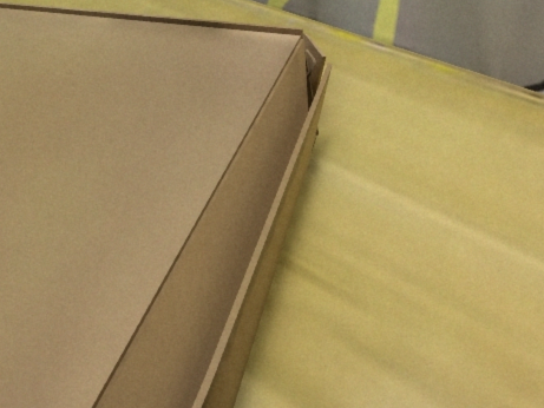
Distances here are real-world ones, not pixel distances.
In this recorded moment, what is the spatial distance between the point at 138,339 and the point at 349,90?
17.1 cm

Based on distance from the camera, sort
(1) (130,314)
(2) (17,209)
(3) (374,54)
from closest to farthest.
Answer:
(1) (130,314) < (2) (17,209) < (3) (374,54)

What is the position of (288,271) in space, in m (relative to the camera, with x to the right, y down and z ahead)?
(0.006, 0.024, 0.167)

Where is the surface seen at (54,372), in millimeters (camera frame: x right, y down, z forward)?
(-43, 33, 96)

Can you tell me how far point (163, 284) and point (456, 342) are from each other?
9.3 cm

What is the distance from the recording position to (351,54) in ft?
0.835

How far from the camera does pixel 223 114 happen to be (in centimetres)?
14.8

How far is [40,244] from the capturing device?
0.388ft

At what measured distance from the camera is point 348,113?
22.2 centimetres

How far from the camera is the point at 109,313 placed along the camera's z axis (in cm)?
10.4

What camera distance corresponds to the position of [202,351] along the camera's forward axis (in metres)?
0.116

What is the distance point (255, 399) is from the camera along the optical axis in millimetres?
139

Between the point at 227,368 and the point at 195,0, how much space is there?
0.843 ft

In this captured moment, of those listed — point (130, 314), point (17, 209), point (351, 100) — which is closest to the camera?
point (130, 314)

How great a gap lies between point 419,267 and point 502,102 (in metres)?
0.106

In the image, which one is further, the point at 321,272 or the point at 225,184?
the point at 321,272

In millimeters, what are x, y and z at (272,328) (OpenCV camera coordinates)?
(0, 40, 153)

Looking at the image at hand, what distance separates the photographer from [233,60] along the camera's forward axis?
0.169 meters

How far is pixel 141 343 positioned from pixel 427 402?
0.084 metres

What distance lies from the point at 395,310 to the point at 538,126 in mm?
116

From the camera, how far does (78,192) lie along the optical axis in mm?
129

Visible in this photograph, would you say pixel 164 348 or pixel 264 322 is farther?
pixel 264 322

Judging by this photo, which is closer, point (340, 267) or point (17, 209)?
point (17, 209)
